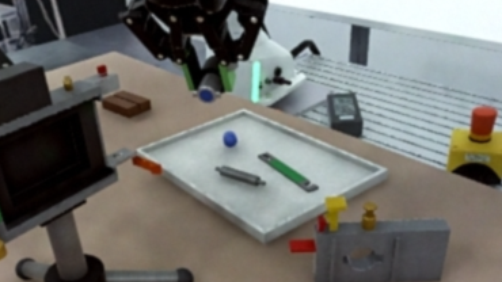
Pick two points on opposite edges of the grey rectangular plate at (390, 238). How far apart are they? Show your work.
Real span ≈ 12.5 cm
Opposite edges: (289, 242), (448, 237)
Apparent span = √((448 − 289)² + (242 − 237)²) = 159 px
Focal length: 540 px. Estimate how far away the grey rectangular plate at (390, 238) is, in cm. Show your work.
Distance from the camera = focal length × real span ÷ apparent span = 540 × 12.5 ÷ 159 = 42.5 cm
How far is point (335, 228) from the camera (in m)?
0.432
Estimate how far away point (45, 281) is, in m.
0.419
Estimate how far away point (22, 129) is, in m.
0.346
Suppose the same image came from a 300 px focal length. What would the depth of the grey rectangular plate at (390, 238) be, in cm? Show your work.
Distance from the camera = focal length × real span ÷ apparent span = 300 × 12.5 ÷ 159 = 23.6 cm
